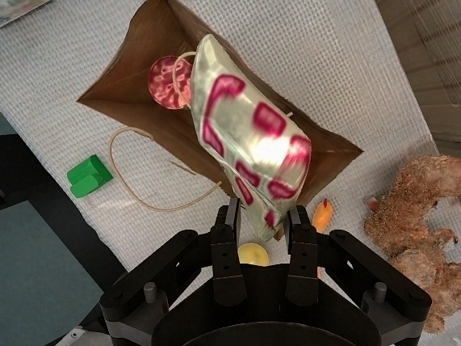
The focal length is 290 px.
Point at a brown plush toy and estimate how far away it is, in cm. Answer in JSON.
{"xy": [401, 241], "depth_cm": 54.2}
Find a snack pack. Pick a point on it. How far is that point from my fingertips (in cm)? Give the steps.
Where the fingertips would meet: at (262, 214), depth ≈ 20.1 cm
Snack pack: at (235, 140), depth ≈ 15.8 cm
Forward = object depth − fingertip depth = 15.8 − 20.1 = -4.3 cm
Right of the fingertips ≈ -1.5 cm
Down from the fingertips ≈ -4.3 cm
Total distance = √(forward² + right² + down²) = √((-4.3)² + (-1.5)² + (-4.3)²) = 6.3 cm
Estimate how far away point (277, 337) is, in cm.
7.1
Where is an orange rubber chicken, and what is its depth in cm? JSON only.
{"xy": [325, 214], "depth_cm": 59.6}
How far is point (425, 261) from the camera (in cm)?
48.7
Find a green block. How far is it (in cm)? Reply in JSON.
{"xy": [90, 170], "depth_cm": 57.8}
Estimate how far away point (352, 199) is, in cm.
62.3
